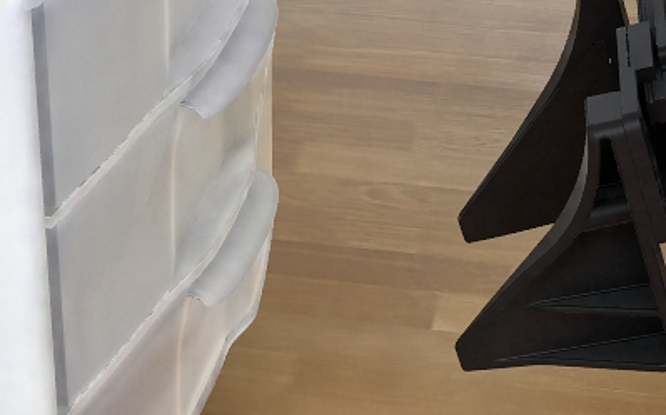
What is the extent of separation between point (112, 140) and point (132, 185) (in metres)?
0.028

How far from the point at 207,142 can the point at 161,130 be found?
78 mm

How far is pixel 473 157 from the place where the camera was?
1.221 meters

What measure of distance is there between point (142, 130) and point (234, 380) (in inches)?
10.32

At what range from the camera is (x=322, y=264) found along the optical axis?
115.1 centimetres

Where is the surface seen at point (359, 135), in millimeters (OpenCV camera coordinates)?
(13, -34, 1237)

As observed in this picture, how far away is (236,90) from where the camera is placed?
878mm

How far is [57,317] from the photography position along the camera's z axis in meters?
0.823

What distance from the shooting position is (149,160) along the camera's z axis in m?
0.854

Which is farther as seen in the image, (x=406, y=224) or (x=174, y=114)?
(x=406, y=224)

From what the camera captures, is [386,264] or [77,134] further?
[386,264]

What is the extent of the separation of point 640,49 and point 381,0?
50.4 cm

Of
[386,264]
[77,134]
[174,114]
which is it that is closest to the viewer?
[77,134]

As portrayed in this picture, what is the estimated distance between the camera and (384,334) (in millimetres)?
1110

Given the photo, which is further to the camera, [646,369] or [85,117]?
[646,369]

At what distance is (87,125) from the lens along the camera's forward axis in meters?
0.803

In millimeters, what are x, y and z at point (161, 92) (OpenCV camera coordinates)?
(-56, -38, 850)

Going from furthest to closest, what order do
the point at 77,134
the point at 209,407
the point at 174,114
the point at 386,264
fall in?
the point at 386,264 > the point at 209,407 > the point at 174,114 > the point at 77,134

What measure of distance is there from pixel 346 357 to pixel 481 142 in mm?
177

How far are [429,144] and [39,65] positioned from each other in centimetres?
48.0

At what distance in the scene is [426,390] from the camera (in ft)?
3.537

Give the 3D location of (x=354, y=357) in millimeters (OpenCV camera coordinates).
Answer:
(9, 64, 1096)

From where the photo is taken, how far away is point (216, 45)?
0.879 m
